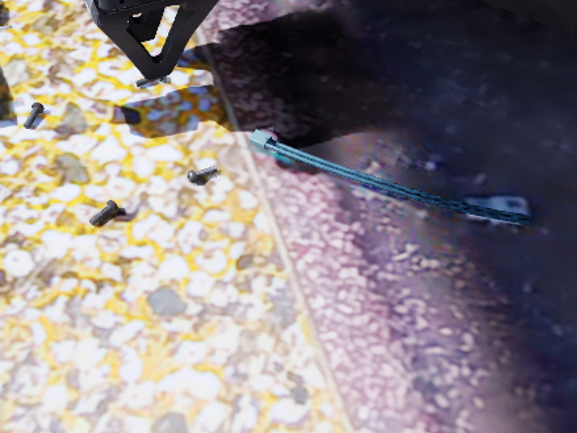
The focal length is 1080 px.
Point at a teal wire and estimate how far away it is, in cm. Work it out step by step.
Location: (459, 207)
Edges: (249, 137), (528, 224)
Size in the image = sqrt((528 - 249)^2 + (224 - 137)^2) = 292 px
Physical size: about 15.4 cm
Distance from the camera = focal length * physical size / size in the image = 1080 * 15.4 / 292 = 57.0 cm
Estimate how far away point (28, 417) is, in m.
0.473
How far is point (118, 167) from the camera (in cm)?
56.7
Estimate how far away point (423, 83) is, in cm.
62.1
